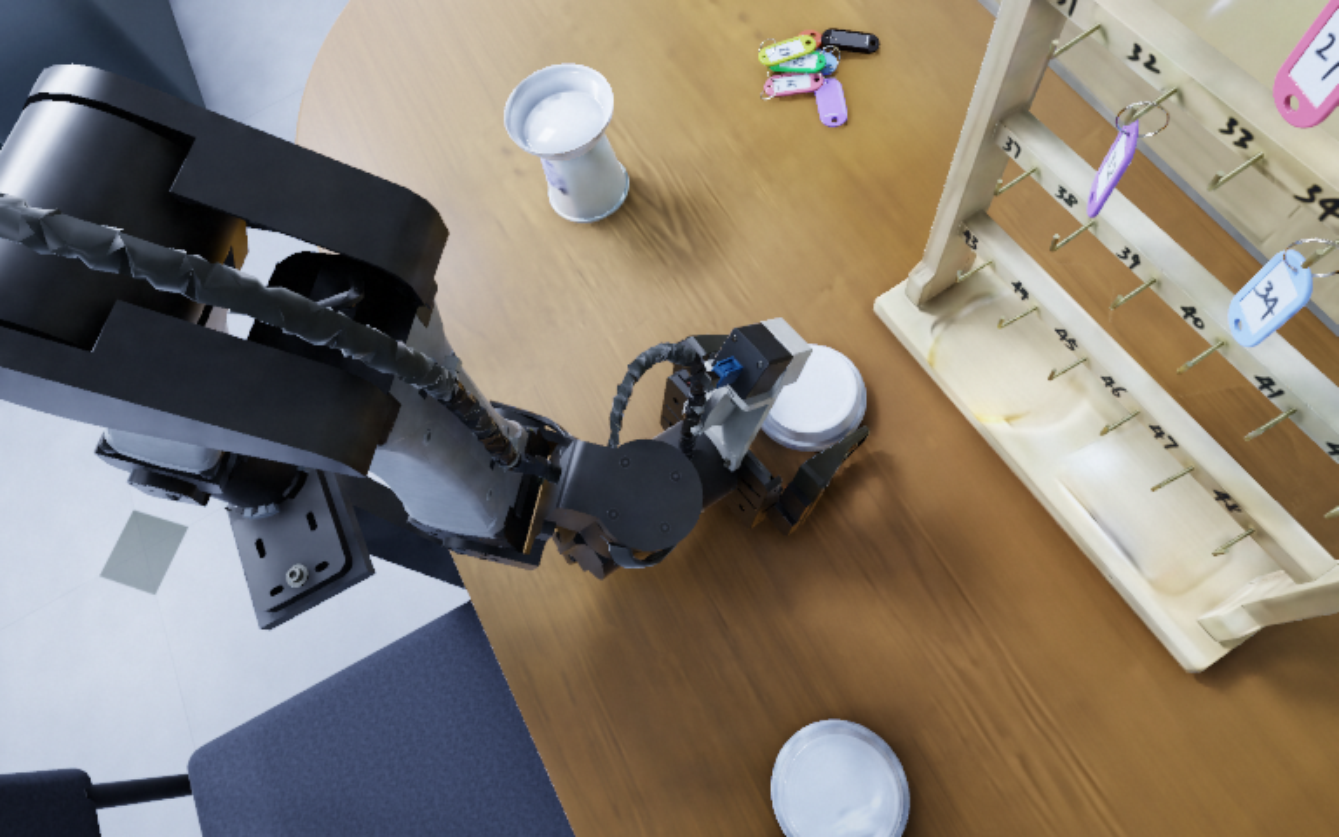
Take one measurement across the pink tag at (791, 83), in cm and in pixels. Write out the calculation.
True size: about 5.1 cm
Edges: (763, 88), (824, 79)
Apparent size = sqrt((824 - 763)^2 + (88 - 79)^2) = 62 px
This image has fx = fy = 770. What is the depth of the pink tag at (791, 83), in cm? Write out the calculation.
Depth = focal length * true size / apparent size = 770 * 5.1 / 62 = 63.3 cm
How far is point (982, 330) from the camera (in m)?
0.54
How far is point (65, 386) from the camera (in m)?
0.20
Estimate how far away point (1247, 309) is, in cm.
30.0
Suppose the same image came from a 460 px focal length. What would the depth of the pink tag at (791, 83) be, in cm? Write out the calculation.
Depth = focal length * true size / apparent size = 460 * 5.1 / 62 = 37.8 cm
